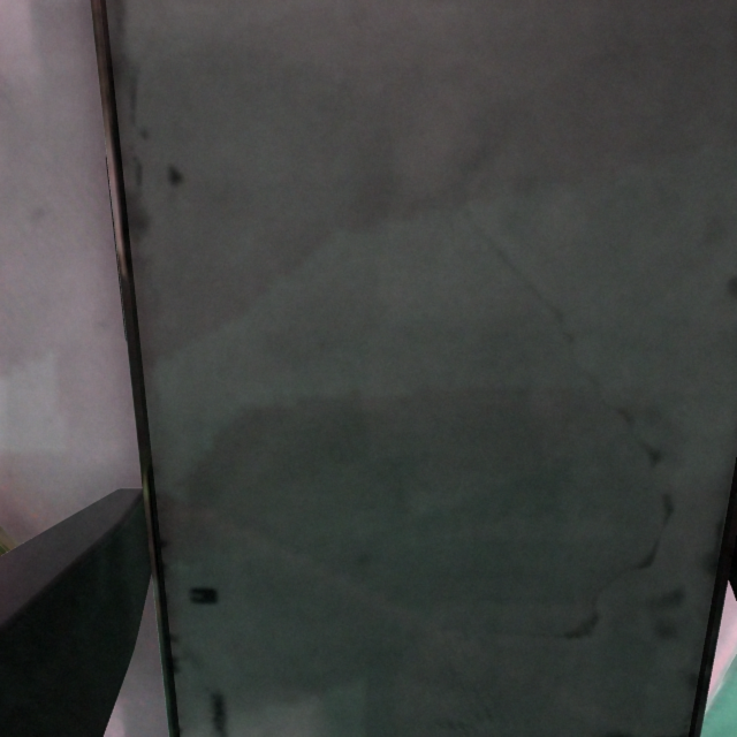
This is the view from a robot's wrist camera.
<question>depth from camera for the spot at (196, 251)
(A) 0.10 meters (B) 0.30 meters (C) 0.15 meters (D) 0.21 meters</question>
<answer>(A) 0.10 meters</answer>
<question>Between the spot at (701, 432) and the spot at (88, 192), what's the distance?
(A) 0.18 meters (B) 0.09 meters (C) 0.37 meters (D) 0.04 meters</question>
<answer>(B) 0.09 meters</answer>
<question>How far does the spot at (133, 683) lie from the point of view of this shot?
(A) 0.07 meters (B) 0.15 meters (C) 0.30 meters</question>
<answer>(B) 0.15 meters</answer>
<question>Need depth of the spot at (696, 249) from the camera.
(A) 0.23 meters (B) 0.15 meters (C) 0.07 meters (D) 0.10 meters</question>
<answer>(D) 0.10 meters</answer>
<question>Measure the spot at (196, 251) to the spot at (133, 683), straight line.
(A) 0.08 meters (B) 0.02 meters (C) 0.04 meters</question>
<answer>(A) 0.08 meters</answer>
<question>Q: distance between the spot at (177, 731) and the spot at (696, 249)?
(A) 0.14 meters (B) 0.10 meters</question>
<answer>(B) 0.10 meters</answer>
